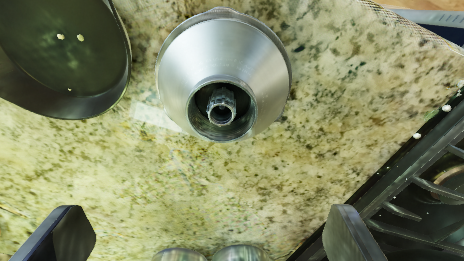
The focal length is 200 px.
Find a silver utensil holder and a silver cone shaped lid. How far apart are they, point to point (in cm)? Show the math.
Silver utensil holder: pixel (233, 255), depth ≈ 36.8 cm
Silver cone shaped lid: pixel (204, 63), depth ≈ 15.2 cm
Offset across the image ≈ 30.8 cm
Depth offset = 36.8 − 15.2 = 21.6 cm
Total distance = √(offset across the image² + depth offset²) = √(30.8² + 21.6²) = 37.6 cm
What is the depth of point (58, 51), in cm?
20.8
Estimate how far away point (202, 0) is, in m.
0.190
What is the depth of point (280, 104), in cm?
19.0
